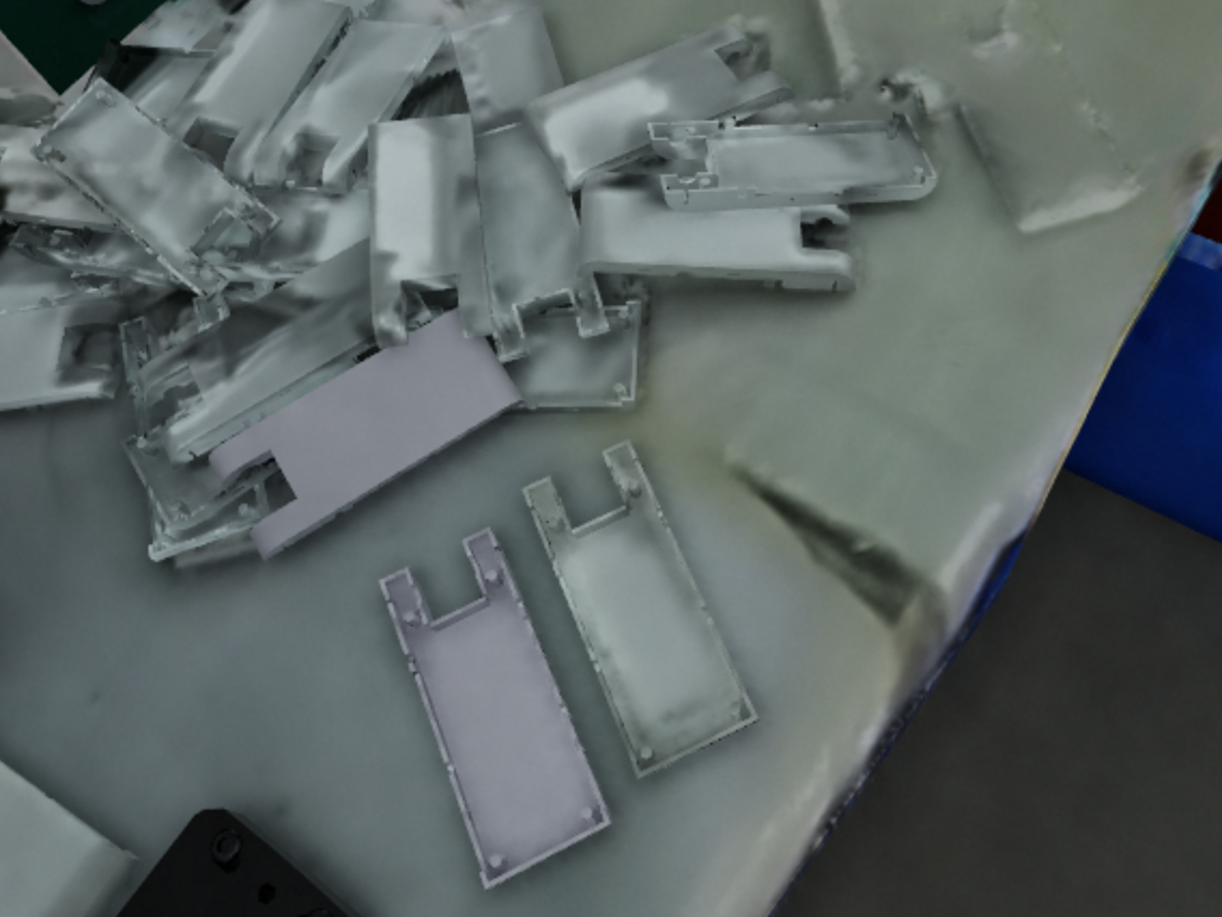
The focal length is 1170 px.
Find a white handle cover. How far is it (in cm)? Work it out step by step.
Location: (523, 823)
Opposite edges: (434, 729), (556, 680)
Size in pixels = sqrt((556 - 434)^2 + (729 - 680)^2) = 131 px
Physical size: about 4.2 cm
Distance = focal length * physical size / size in pixels = 1170 * 4.2 / 131 = 37.5 cm
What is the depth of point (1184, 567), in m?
0.64
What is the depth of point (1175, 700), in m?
0.61
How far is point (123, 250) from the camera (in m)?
0.48
